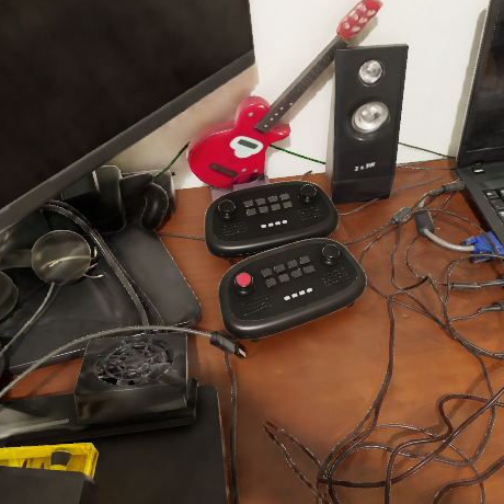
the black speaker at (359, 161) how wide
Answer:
8.7 cm.
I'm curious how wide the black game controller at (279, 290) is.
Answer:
8.7 cm.
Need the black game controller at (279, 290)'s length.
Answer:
14.9 cm.
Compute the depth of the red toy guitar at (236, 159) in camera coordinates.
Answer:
61.5 cm.
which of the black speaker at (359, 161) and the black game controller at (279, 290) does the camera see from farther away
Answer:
The black speaker.
